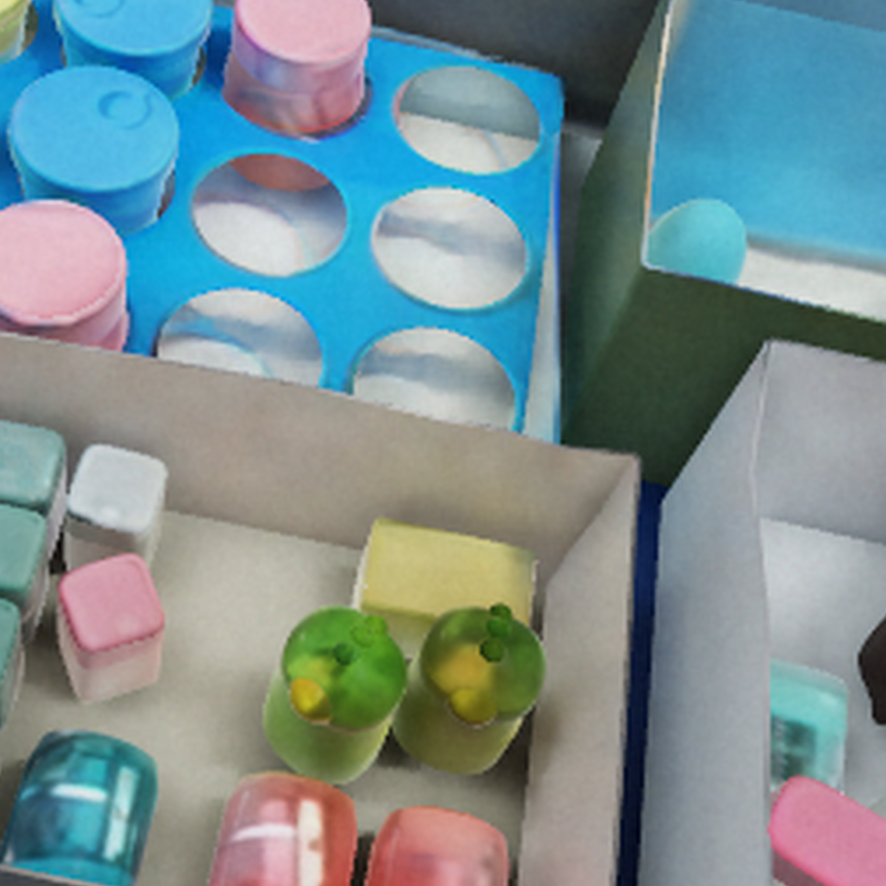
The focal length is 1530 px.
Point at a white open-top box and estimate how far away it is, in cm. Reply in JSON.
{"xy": [744, 576], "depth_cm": 36.0}
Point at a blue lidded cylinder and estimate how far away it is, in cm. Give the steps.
Location: (82, 110)
Opposite edges: (10, 116), (171, 170)
Size in pixels = sqrt((171 - 10)**2 + (170 - 116)**2) = 170 px
Real size ~ 4.8 cm
Depth = focal length * real size / size in pixels = 1530 * 4.8 / 170 = 43.2 cm
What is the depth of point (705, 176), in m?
0.484
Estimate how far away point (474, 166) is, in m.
0.515
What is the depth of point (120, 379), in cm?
38.1
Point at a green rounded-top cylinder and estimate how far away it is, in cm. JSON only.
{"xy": [499, 684], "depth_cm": 35.6}
